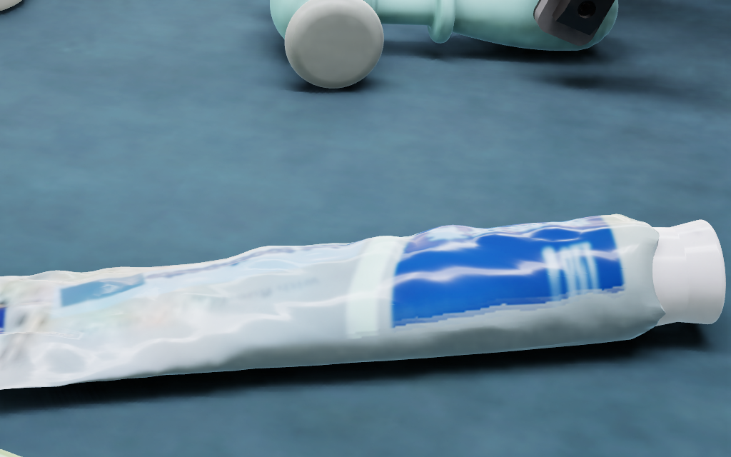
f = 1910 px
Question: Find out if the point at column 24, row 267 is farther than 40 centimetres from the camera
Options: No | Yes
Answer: Yes

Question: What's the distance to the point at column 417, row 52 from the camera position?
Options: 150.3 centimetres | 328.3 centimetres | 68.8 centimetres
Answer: 68.8 centimetres

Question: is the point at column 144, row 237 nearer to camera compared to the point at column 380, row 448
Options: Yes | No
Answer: No

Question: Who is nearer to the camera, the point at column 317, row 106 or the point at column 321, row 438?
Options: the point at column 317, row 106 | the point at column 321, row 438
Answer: the point at column 321, row 438

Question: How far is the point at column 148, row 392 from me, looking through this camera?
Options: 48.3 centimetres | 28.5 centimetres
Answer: 48.3 centimetres

